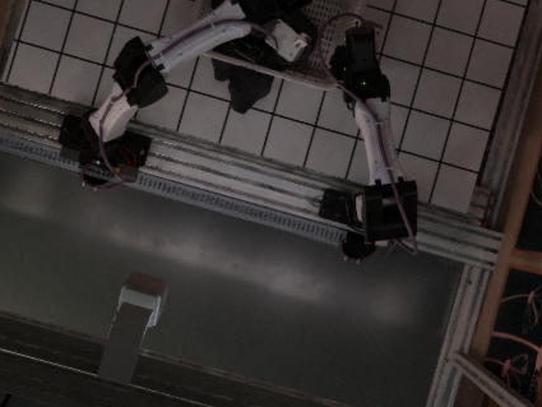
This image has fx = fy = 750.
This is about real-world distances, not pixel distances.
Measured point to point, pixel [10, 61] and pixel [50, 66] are 0.3 ft apart.
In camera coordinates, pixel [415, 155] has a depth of 5.6 ft.
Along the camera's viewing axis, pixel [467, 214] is 5.7 ft out.
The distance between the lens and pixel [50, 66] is 5.6 ft.
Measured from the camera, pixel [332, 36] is 5.6 ft away.
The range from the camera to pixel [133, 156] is 5.6 ft.
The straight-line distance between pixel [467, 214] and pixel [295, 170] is 1.4 ft.
